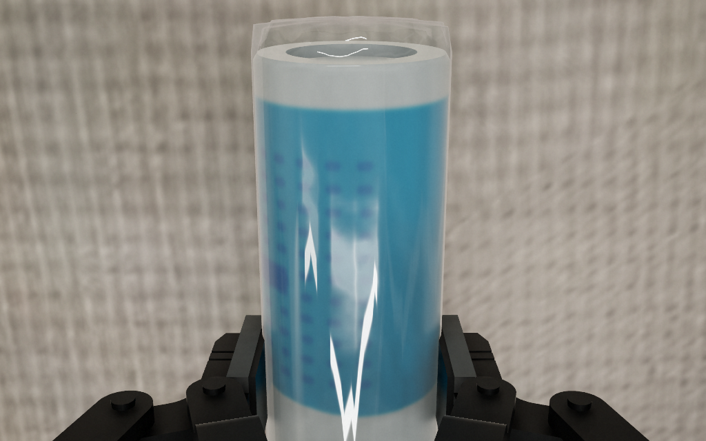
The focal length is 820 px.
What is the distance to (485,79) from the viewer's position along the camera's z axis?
0.274 m

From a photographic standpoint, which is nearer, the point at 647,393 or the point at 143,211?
the point at 143,211

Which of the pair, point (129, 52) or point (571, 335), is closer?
point (129, 52)

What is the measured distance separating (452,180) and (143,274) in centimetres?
11.7

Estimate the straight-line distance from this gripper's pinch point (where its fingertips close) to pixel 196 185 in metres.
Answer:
0.100

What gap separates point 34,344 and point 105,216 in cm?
5.9

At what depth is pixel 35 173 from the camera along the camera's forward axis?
0.285m

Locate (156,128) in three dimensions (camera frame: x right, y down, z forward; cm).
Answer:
(-6.8, -3.2, 28.0)

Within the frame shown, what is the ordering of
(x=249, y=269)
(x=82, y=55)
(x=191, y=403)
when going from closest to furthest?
1. (x=191, y=403)
2. (x=82, y=55)
3. (x=249, y=269)

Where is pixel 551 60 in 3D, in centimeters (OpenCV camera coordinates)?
(6.6, -5.4, 27.3)

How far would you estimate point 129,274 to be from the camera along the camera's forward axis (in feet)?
0.978

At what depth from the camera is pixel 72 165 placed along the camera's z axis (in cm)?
28.4

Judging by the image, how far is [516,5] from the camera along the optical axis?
26.7 centimetres

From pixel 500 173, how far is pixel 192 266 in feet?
0.379

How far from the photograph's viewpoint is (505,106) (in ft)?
0.909

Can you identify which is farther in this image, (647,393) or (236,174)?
(647,393)

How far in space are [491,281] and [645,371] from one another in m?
0.071

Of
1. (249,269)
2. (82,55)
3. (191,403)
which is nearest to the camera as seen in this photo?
(191,403)

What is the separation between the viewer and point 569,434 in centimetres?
16.3

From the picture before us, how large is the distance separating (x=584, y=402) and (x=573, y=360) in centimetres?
14.5

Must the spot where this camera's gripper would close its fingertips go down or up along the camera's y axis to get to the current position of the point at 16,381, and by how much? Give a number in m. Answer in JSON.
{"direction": "down", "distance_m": 0.025}

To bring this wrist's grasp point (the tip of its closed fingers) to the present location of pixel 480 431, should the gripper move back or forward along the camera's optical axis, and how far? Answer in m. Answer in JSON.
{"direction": "back", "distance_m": 0.066}

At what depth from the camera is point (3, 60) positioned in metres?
0.273

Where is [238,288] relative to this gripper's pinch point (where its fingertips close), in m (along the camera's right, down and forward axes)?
(-0.042, -0.011, 0.082)

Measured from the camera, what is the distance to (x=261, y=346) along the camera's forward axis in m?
0.198

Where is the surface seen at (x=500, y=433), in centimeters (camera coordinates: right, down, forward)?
(2.7, 3.9, 15.1)

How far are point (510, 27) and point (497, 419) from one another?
0.489 ft
